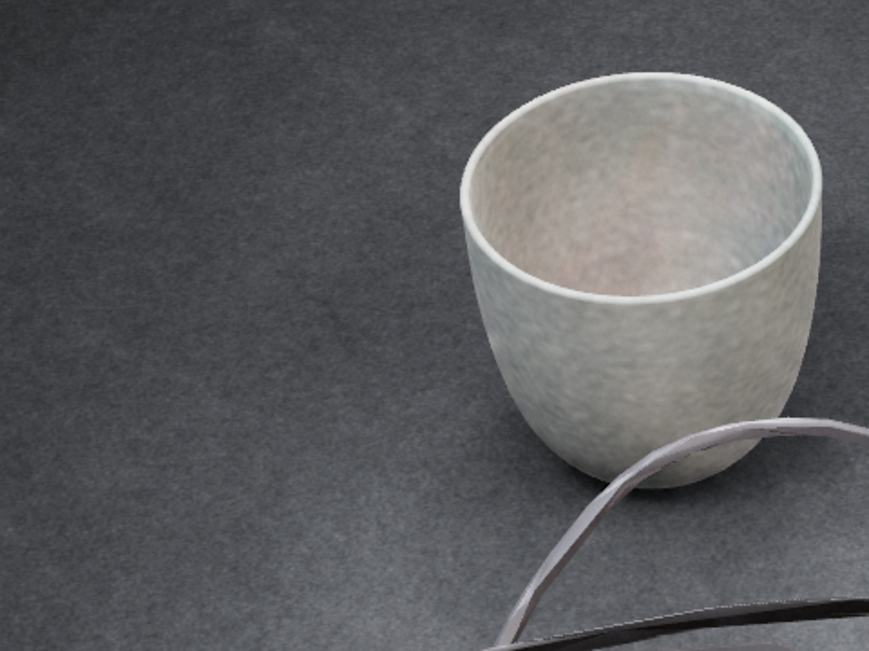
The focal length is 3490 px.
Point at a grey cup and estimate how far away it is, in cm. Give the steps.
Pixel: (607, 261)
Edges: (483, 319), (821, 206)
Apparent size = √((821 - 483)² + (319 - 206)²) = 356 px
Actual size ≈ 10.3 cm
Distance = focal length · actual size / apparent size = 3490 · 10.3 / 356 = 101.0 cm
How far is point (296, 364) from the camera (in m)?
1.109
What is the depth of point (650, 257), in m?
1.087
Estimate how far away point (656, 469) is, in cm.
70.5
